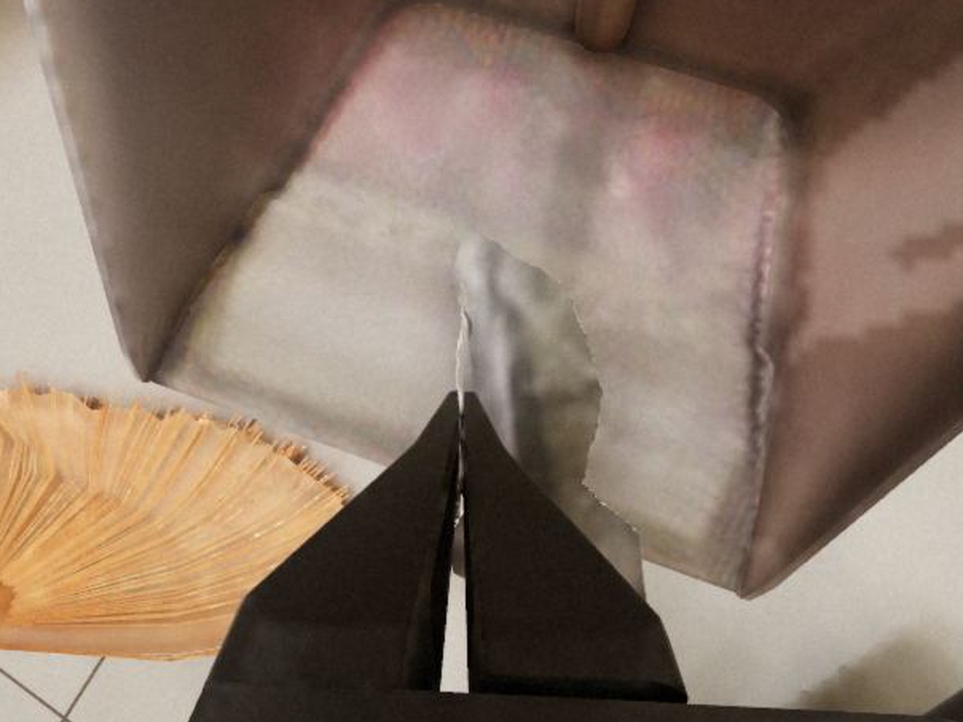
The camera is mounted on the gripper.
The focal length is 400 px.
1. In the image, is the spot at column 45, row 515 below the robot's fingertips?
Yes.
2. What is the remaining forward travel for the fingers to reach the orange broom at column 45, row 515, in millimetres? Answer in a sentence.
Projected onto the approach axis, the distance from the fingertips to the orange broom at column 45, row 515 comes to 71 mm.
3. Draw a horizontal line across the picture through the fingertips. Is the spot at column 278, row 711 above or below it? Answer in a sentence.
The spot at column 278, row 711 appears below the fingertips in the picture.
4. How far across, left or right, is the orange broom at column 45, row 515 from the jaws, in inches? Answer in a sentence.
The left-right offset of the orange broom at column 45, row 515 with respect to the end effector is 11.6 in left.
